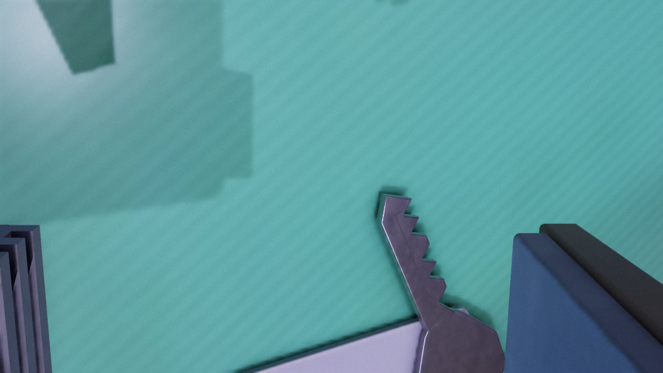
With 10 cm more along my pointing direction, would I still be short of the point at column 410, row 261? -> no
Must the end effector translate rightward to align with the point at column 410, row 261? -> yes
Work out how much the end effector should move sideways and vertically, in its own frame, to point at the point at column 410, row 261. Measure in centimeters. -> 2.5 cm right; 2.4 cm down
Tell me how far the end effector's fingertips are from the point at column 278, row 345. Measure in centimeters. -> ~8.5 cm
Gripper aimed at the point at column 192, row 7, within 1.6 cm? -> no
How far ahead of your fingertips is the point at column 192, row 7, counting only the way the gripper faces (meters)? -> ~0.066 m
